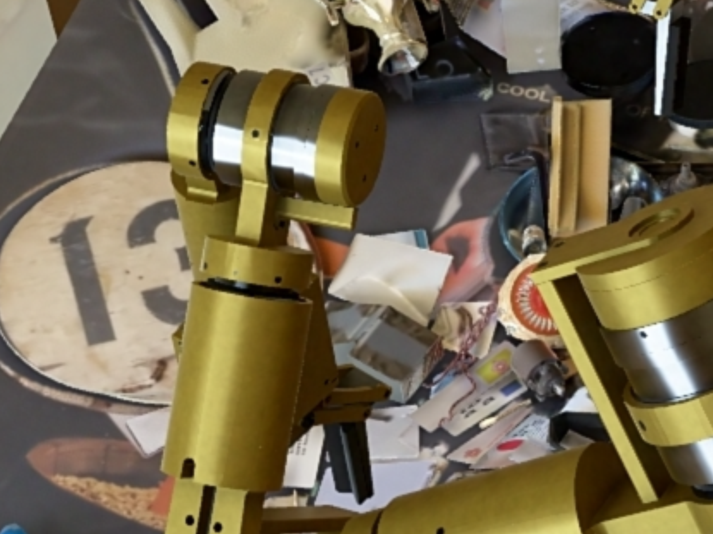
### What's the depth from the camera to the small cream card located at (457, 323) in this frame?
Looks like 306 centimeters.

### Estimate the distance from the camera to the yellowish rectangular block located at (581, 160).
It's roughly 311 centimeters from the lens.

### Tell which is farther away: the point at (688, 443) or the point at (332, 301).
It's the point at (332, 301).

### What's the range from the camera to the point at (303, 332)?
238 centimeters from the camera.

